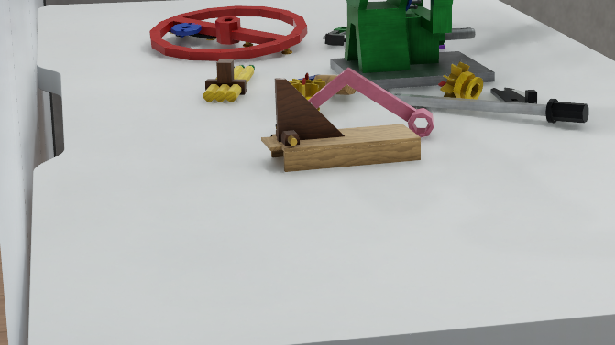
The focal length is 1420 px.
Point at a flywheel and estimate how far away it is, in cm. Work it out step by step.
Position in the image: (224, 24)
Endpoints: (150, 40), (306, 26)
Span in the image = √((306 - 150)² + (40 - 26)²) = 157 px
Real span ≈ 17.4 cm
Depth = focal length × real span / span in the image = 1420 × 17.4 / 157 = 157.4 cm
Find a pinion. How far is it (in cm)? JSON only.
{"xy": [471, 84], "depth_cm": 132.2}
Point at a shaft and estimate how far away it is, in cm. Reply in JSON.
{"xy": [550, 109], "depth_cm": 125.0}
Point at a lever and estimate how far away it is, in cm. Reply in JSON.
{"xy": [319, 97], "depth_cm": 121.7}
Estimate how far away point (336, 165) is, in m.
1.123
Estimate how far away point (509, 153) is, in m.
1.167
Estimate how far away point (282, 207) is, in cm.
102.5
